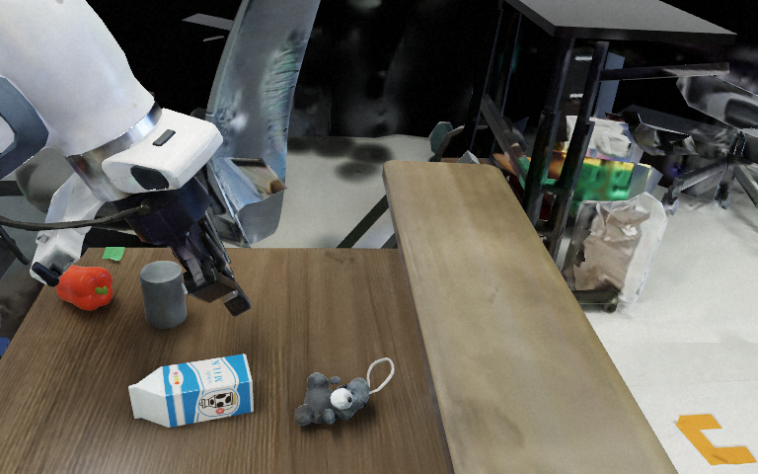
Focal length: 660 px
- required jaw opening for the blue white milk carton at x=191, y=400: 0.05 m
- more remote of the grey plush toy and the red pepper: the red pepper
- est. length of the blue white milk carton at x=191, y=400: 0.11 m
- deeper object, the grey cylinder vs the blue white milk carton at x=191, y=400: the grey cylinder
